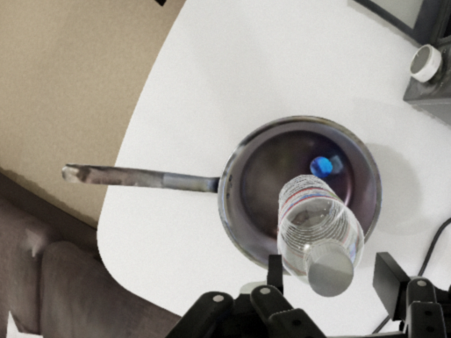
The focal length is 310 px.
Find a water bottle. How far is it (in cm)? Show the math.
Pixel: (304, 217)
Edge pixels: (277, 239), (353, 214)
Apparent span = √((353 - 277)² + (239 - 214)²) = 80 px
True span ≈ 5.5 cm
Distance from the camera = focal length × true span / apparent span = 310 × 5.5 / 80 = 21.3 cm
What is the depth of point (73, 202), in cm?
114.3
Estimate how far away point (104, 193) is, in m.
1.130
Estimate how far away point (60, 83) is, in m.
1.015
